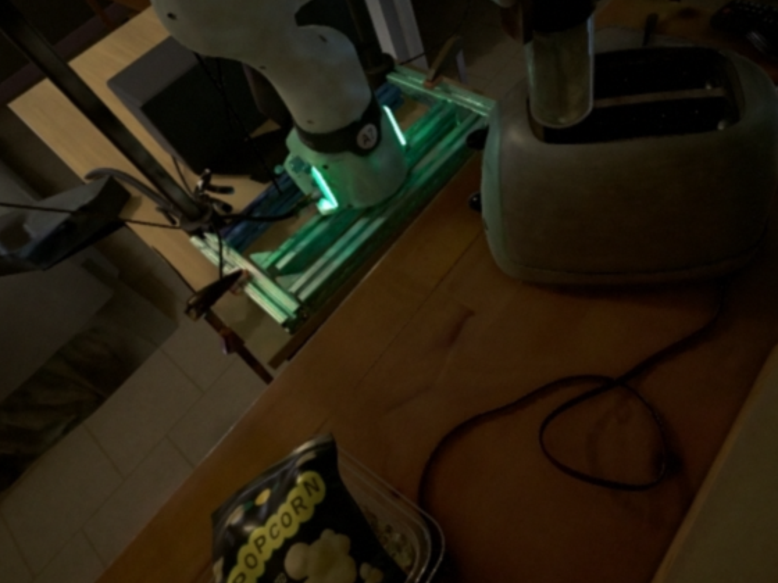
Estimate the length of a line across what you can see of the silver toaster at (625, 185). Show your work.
True size ≈ 22.4 cm
Edge pixels: (625, 48), (625, 288)
Apparent size = 288 - 48 = 240 px
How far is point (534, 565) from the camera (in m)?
0.419
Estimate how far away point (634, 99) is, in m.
0.431
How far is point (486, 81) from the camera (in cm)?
212.6
